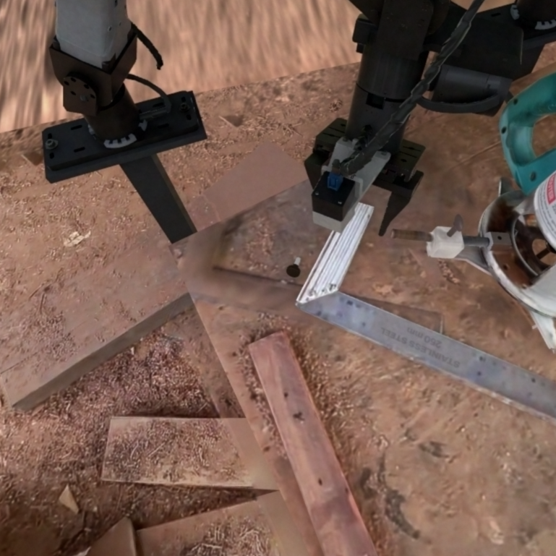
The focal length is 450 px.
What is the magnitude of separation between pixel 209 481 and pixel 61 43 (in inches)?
38.29

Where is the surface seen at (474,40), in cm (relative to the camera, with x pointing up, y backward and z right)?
(18.7, -33.6, 15.5)

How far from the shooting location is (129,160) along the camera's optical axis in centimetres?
60.6

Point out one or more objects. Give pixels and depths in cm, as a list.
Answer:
- short plank (213,463): 112.9 cm
- steel try square (311,297): 48.3 cm

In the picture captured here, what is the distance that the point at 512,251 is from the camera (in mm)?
441

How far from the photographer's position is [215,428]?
1160 millimetres

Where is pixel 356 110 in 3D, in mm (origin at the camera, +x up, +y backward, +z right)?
(155, -406, 73)

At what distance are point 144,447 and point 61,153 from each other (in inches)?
31.80

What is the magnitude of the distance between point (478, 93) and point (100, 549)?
3.958ft

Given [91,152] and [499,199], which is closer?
[499,199]

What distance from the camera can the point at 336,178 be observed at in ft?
1.19

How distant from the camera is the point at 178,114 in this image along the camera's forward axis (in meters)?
0.60

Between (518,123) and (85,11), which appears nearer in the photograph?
(85,11)

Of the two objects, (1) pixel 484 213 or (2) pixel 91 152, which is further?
(2) pixel 91 152

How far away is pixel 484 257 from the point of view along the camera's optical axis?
17.74 inches

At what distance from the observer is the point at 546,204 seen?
0.39 metres

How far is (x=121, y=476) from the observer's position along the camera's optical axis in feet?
3.74

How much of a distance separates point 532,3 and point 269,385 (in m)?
0.62
